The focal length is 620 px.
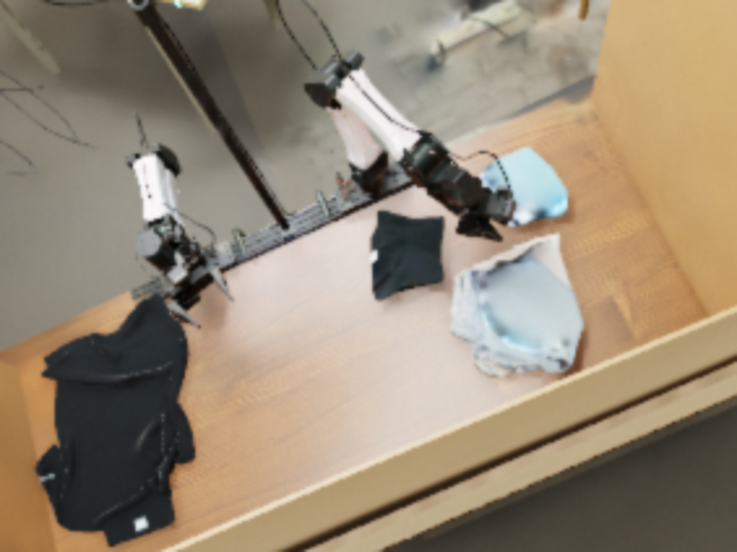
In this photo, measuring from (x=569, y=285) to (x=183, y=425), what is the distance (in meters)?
0.961

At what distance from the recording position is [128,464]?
145.8 centimetres

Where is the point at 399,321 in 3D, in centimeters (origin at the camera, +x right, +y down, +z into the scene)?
(7.5, 11.4, 148.6)

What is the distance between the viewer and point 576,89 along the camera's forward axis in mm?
1655

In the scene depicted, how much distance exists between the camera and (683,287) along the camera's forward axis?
1.388 m

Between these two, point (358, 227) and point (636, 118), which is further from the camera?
point (358, 227)

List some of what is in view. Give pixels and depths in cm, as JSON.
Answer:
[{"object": "light blue denim clothes", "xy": [496, 303], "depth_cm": 137.7}, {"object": "black folded clothes", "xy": [404, 246], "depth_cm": 151.3}]

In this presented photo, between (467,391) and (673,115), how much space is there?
2.272 ft

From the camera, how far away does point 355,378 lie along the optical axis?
1448 mm

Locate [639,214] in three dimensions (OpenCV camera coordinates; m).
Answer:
(0.636, -0.138, 1.480)

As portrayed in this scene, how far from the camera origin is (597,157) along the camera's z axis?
61.55 inches

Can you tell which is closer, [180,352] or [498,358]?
[498,358]

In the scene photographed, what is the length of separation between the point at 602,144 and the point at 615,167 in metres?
0.074

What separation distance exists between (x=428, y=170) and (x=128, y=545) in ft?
3.533

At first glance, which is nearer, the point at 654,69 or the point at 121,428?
the point at 654,69

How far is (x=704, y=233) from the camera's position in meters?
1.256

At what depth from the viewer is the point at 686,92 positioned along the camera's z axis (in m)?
1.165

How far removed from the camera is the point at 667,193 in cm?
136.1
